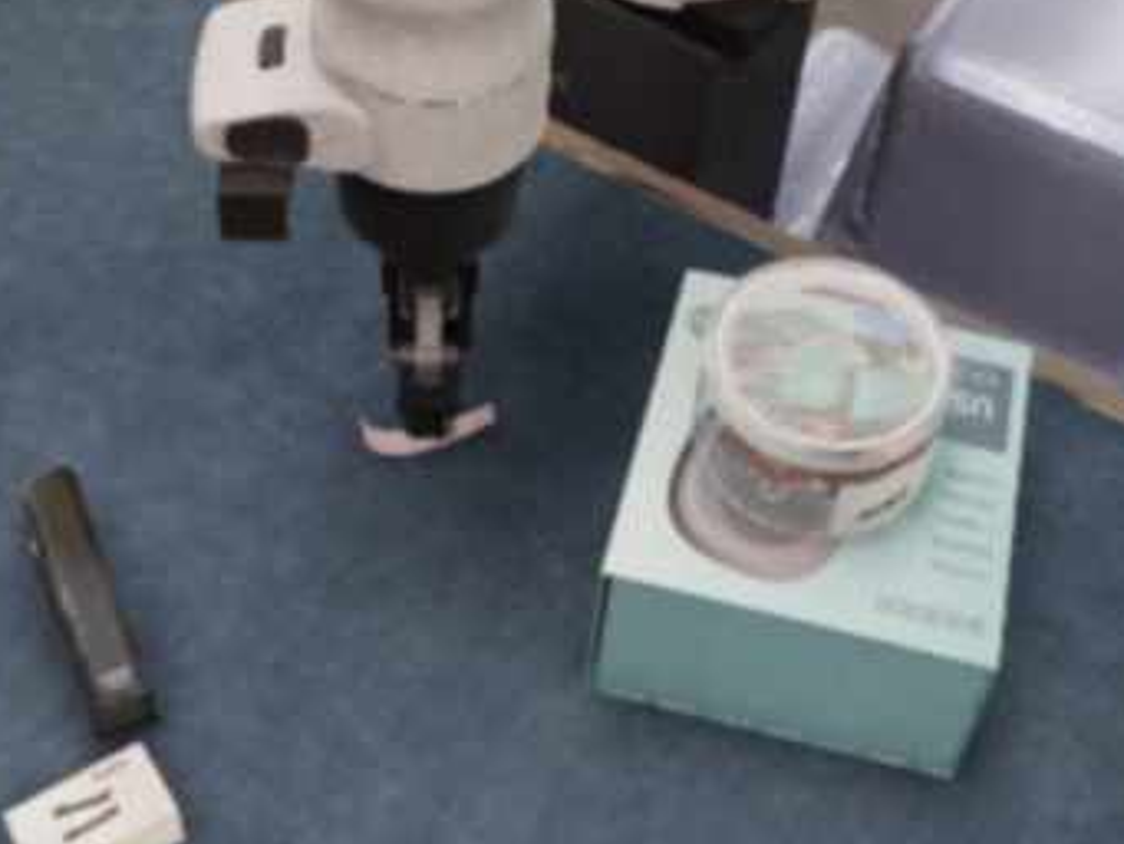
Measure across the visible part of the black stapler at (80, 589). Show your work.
Real span ≈ 11.9 cm
Edges: (40, 475), (131, 731)
Apparent span = sqrt((131 - 40)^2 + (731 - 475)^2) = 272 px
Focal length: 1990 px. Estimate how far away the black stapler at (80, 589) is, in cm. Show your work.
Depth = focal length * real span / apparent span = 1990 * 11.9 / 272 = 87.1 cm
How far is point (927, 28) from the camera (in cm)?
115.1
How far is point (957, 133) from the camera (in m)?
1.145
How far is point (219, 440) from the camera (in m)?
0.964
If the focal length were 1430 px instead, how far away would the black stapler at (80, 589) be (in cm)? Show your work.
Depth = focal length * real span / apparent span = 1430 * 11.9 / 272 = 62.6 cm
